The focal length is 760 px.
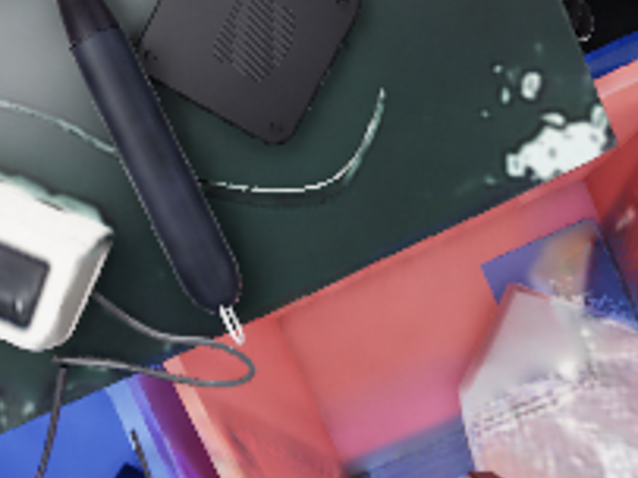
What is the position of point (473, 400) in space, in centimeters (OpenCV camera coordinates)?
(16.9, 18.0, 82.9)

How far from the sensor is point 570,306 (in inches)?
32.51

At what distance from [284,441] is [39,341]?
1.093 feet

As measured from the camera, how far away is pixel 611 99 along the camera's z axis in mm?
557

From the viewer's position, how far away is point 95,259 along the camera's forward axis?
44.2 cm

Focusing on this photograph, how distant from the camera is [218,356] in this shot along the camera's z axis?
2.086 feet

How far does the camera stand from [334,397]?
0.87m

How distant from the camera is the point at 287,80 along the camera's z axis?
446 mm

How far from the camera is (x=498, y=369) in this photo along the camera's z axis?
0.82 metres

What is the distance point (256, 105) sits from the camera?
0.45 m

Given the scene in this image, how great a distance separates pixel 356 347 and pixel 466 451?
179 mm

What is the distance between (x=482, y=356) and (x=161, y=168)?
51.4 cm

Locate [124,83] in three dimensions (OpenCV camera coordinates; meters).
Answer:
(-0.109, -0.086, 0.426)
